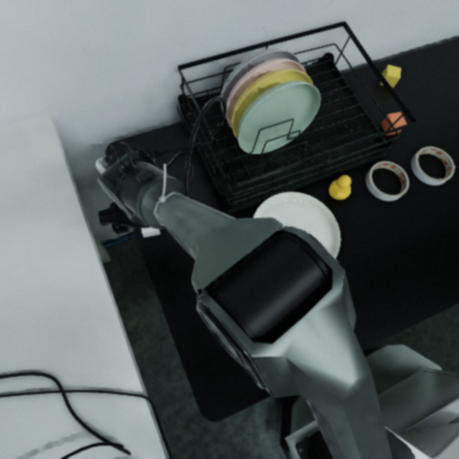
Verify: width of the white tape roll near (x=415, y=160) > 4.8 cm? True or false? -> True.
